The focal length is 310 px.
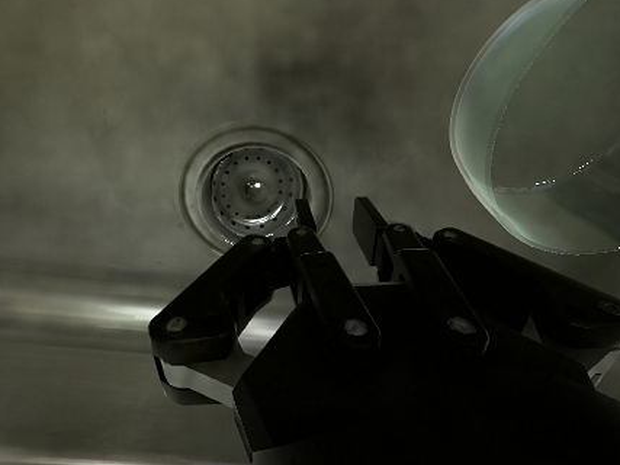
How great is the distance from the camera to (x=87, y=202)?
0.219 meters

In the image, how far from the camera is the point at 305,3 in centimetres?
17.0

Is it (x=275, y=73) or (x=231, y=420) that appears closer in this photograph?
(x=275, y=73)

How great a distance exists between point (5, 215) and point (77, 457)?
184 millimetres

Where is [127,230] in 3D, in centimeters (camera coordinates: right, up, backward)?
(-15.2, 0.3, -23.6)

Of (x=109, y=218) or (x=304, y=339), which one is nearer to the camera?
(x=304, y=339)

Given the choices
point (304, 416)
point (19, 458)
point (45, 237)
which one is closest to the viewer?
point (304, 416)

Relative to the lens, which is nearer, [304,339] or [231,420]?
[304,339]

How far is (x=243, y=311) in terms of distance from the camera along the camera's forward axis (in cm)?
11.1

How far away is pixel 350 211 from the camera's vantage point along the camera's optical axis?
0.830 feet

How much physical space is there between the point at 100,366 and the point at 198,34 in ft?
0.826

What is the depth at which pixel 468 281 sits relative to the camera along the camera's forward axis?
0.134 m

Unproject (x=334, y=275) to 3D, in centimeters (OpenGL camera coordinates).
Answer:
(0.6, -1.2, -9.5)

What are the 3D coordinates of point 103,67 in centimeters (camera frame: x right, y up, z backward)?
(-13.0, 10.3, -17.4)

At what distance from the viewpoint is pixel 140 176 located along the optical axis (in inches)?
8.50

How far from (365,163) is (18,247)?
0.291 metres

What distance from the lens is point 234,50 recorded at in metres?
0.179

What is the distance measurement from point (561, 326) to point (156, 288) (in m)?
0.271

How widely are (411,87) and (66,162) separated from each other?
243mm

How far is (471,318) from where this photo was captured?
8.3 cm

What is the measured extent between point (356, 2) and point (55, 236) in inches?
10.85

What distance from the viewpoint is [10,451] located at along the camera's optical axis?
17.6 centimetres

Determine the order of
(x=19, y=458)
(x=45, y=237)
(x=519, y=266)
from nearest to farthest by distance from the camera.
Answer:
(x=519, y=266)
(x=19, y=458)
(x=45, y=237)
